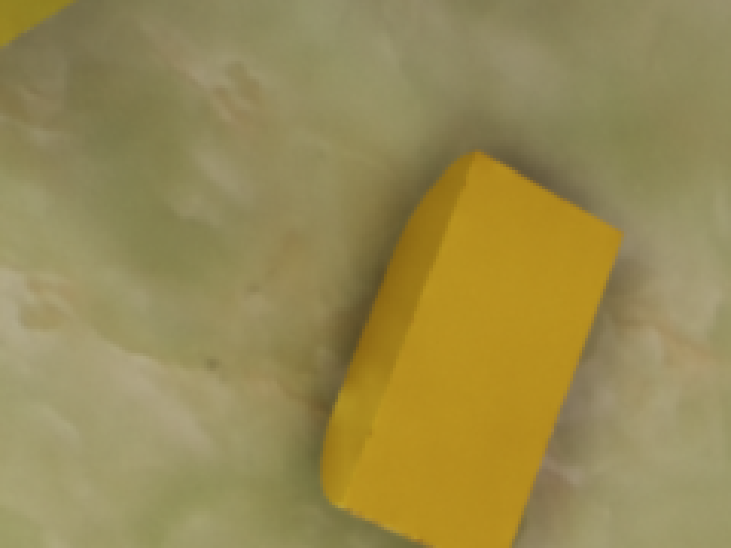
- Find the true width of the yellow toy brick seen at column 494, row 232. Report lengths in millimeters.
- 36 millimetres.
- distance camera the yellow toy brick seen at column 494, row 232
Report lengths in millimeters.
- 300 millimetres.
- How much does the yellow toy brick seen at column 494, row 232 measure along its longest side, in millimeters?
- 64 millimetres.
